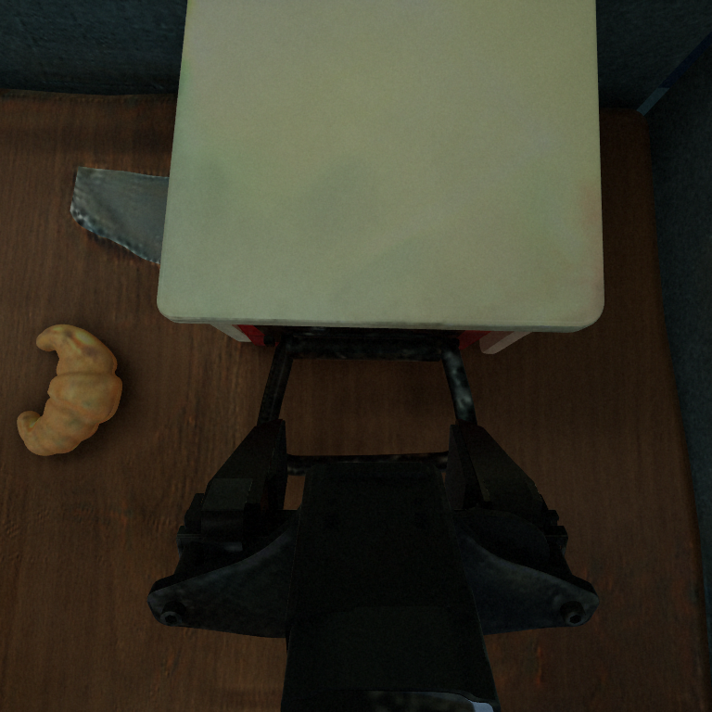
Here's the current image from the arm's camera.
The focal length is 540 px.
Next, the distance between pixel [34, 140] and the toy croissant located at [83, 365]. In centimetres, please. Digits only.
14.0
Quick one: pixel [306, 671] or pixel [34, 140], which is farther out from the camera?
pixel [34, 140]
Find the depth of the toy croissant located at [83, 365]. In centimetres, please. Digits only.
26.3
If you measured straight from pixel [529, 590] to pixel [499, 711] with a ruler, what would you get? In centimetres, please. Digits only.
5.5
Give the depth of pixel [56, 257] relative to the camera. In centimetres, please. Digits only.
29.2
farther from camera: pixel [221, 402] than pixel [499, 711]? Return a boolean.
true
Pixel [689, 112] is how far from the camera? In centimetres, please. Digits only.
29.6
